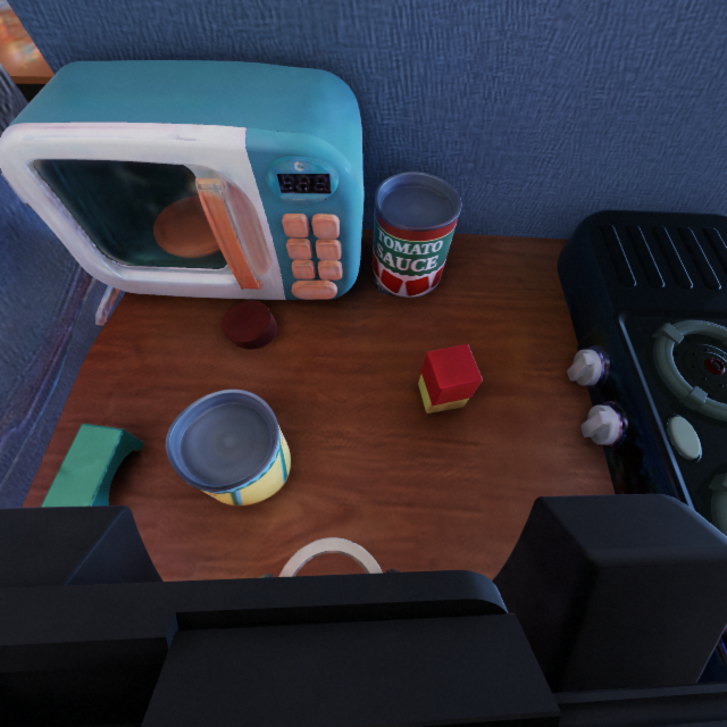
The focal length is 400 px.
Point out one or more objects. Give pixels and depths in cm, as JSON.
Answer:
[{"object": "pineapple can", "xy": [226, 466], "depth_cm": 24.1}, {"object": "white stove button", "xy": [680, 427], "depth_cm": 26.5}, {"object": "stove knob", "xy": [586, 360], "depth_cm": 30.4}, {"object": "ring", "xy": [311, 550], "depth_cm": 14.1}, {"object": "tomato sauce can", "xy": [409, 206], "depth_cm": 32.3}, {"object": "green block", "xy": [91, 453], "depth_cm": 25.9}]

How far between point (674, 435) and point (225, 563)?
30.7 centimetres

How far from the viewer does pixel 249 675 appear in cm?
3.0

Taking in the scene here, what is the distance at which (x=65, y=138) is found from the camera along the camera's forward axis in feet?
0.750

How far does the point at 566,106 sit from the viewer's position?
0.988 ft

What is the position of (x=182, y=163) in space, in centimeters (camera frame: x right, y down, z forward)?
(-10.9, -12.0, 23.8)

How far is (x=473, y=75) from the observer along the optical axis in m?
0.286

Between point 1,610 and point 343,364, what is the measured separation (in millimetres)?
301

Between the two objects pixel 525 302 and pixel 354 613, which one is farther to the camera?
pixel 525 302

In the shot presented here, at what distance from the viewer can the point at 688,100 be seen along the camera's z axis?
294 millimetres

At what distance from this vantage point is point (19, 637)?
1.18 inches

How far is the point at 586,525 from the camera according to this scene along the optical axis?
45mm

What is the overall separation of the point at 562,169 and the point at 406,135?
5.59 inches

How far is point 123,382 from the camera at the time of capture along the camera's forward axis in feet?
1.044

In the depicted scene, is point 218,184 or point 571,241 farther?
point 571,241

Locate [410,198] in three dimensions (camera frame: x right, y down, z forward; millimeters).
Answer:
(39, -137, 328)

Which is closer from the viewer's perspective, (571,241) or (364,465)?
(364,465)

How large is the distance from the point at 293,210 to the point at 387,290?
0.127 meters
